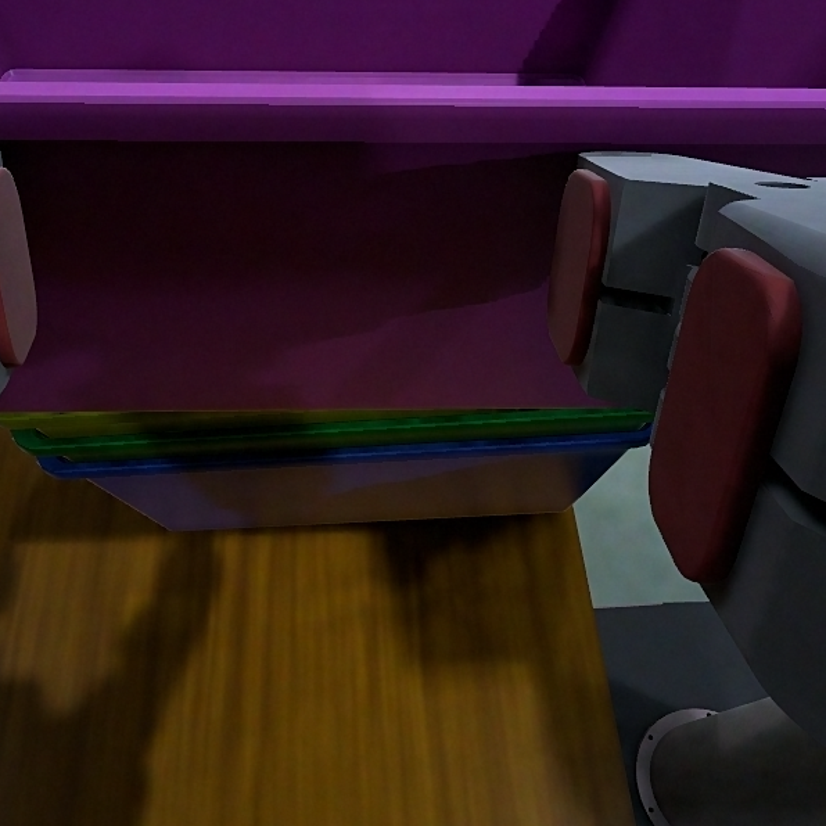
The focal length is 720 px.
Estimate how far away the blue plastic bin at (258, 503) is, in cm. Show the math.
True size ≈ 28.6 cm
Edges: (112, 494), (611, 466)
Size in pixels = √((611 - 112)² + (494 - 466)²) = 500 px
Distance = focal length × true size / size in pixels = 720 × 28.6 / 500 = 41.2 cm
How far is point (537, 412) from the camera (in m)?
0.335
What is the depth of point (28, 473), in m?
0.534
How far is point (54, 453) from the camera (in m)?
0.353
